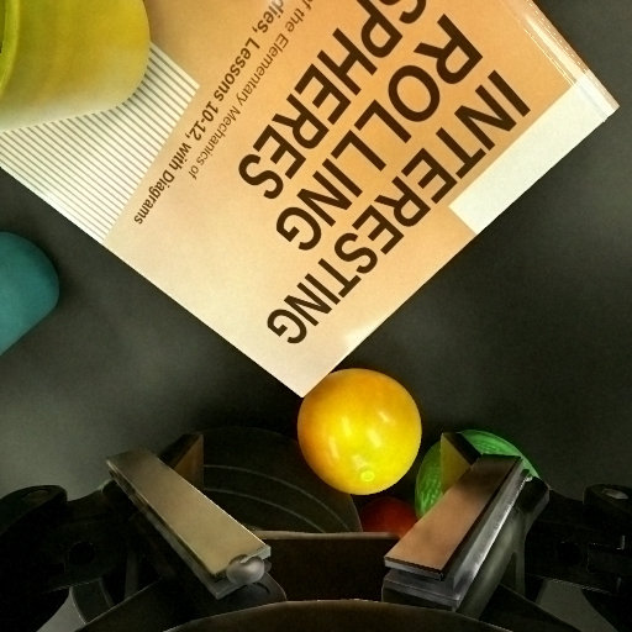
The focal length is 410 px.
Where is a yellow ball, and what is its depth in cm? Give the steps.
Pixel: (361, 431)
Edge pixels: (359, 369), (359, 494)
Size in pixels = 494 − 369 = 125 px
Real size ≈ 6.9 cm
Depth = focal length × real size / size in pixels = 410 × 6.9 / 125 = 22.6 cm
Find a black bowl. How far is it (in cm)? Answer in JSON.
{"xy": [284, 452], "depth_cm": 23.8}
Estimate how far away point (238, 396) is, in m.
0.280
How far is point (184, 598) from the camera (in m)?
0.064
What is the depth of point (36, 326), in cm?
27.3
